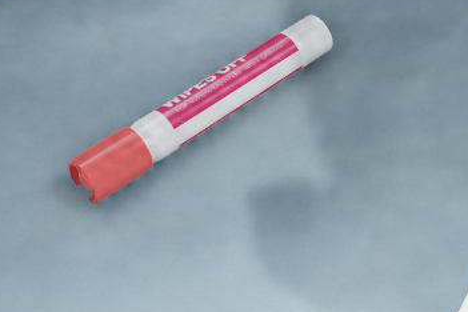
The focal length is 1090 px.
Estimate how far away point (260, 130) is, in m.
0.424
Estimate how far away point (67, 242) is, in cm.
38.6
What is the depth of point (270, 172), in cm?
41.4
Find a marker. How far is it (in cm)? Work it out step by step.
Location: (203, 111)
Endpoints: (223, 68), (245, 103)
Size in the image = sqrt((245 - 223)^2 + (103 - 68)^2) = 41 px
Physical size: about 1.7 cm
Distance = focal length * physical size / size in the image = 1090 * 1.7 / 41 = 45.2 cm
